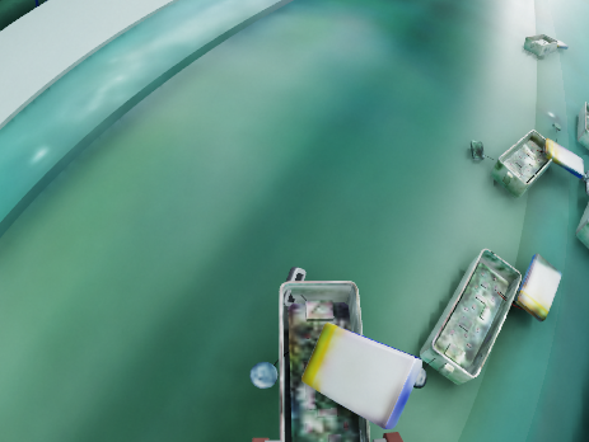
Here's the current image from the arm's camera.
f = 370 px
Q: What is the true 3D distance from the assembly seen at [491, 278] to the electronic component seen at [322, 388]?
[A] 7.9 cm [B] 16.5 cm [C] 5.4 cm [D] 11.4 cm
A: [D] 11.4 cm
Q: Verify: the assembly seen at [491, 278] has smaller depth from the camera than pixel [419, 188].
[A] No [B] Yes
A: [B] Yes
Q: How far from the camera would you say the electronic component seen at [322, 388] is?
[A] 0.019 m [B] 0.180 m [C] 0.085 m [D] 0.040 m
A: [C] 0.085 m
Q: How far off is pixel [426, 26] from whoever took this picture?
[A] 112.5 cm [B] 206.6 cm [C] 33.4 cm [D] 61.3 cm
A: [C] 33.4 cm
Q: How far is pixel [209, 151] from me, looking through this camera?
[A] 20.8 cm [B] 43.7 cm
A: [A] 20.8 cm
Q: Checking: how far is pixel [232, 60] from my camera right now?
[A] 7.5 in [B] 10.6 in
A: [B] 10.6 in
